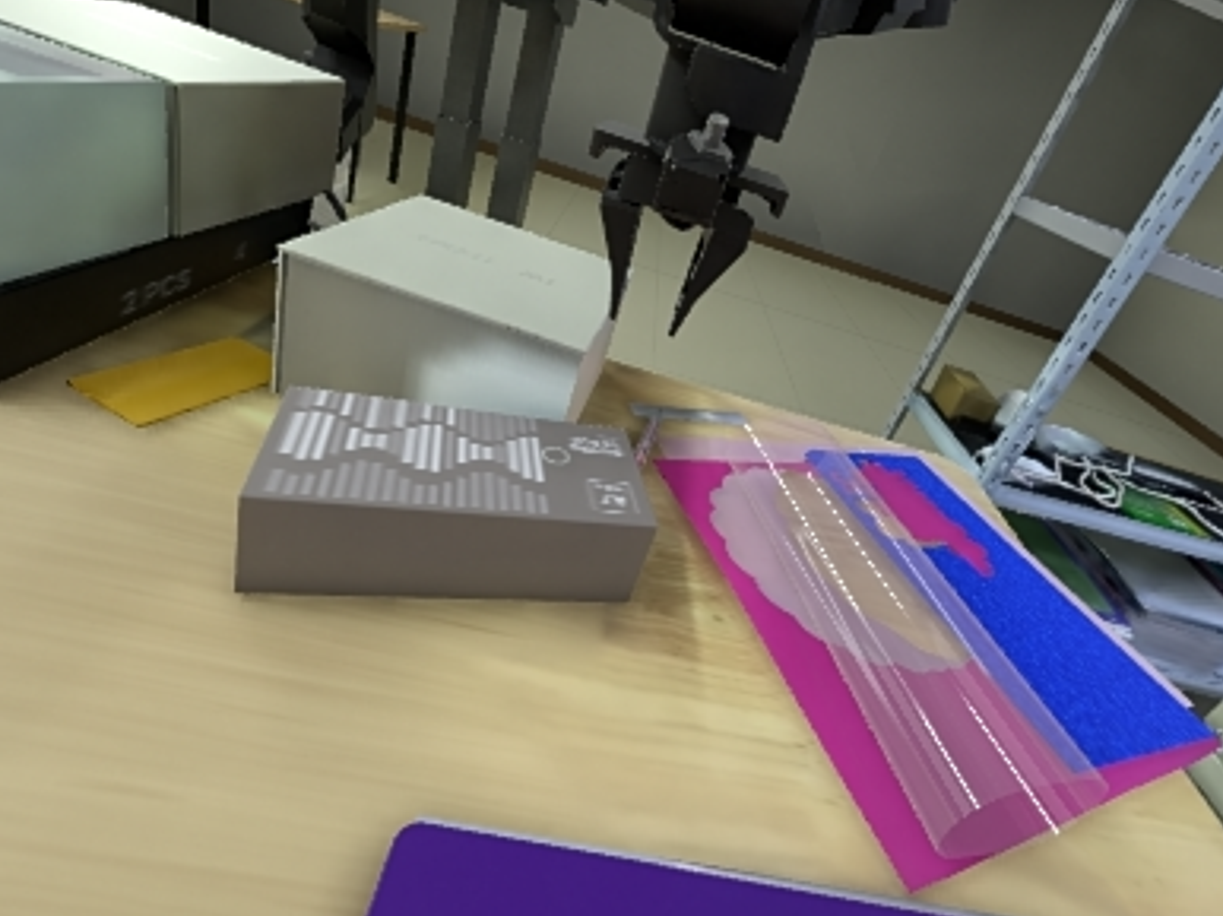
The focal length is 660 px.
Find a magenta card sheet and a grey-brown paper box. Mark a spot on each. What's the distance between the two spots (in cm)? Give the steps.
Magenta card sheet: at (777, 629), depth ≈ 38.7 cm
Grey-brown paper box: at (537, 518), depth ≈ 32.4 cm
Gap in the image plane ≈ 14.9 cm
Depth gap = 38.7 − 32.4 = 6.3 cm
Total distance = √(gap in the image plane² + depth gap²) = √(14.9² + 6.3²) = 16.2 cm
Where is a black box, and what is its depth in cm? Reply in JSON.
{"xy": [74, 312], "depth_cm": 39.5}
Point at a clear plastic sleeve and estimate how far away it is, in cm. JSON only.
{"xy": [850, 549], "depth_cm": 39.1}
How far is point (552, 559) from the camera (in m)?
0.340
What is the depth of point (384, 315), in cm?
40.0
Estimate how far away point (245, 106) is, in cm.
47.4
